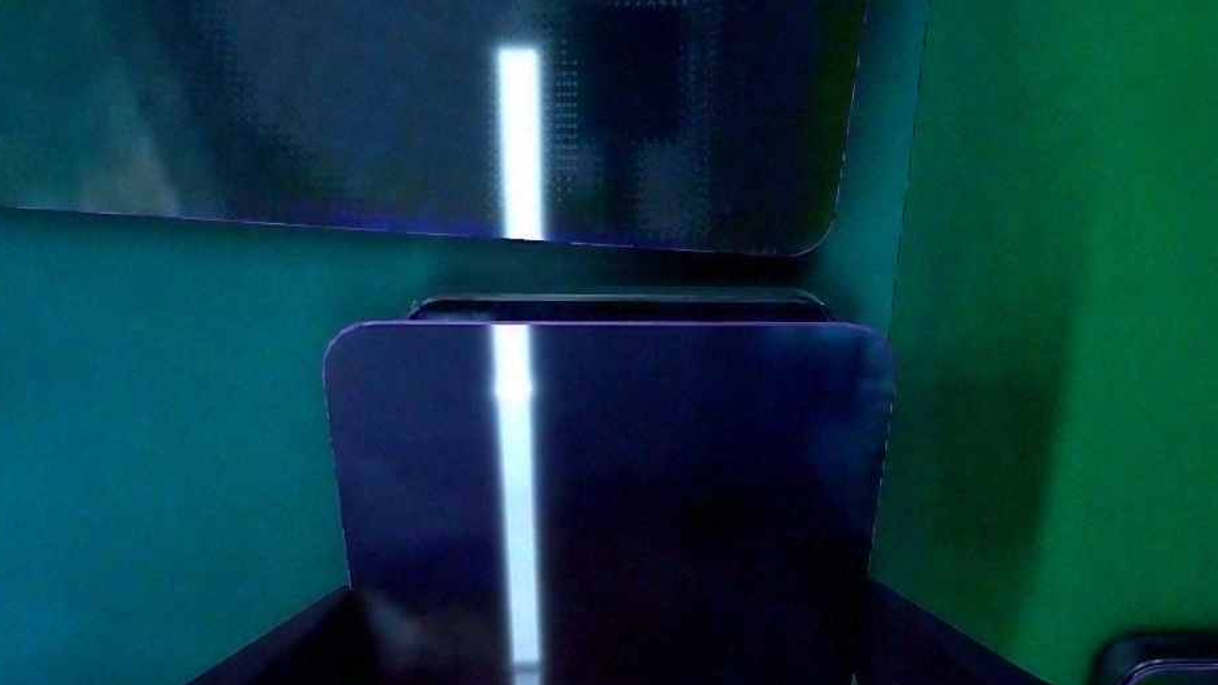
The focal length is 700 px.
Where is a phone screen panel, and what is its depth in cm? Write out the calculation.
Position in the image: (552, 556)
Edges: (347, 560), (870, 560)
Size in pixels = 870 - 347 = 523 px
Real size ~ 7.6 cm
Depth = focal length * real size / size in pixels = 700 * 7.6 / 523 = 10.2 cm
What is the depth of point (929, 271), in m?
0.127
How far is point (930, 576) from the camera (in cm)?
14.5
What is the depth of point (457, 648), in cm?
10.6
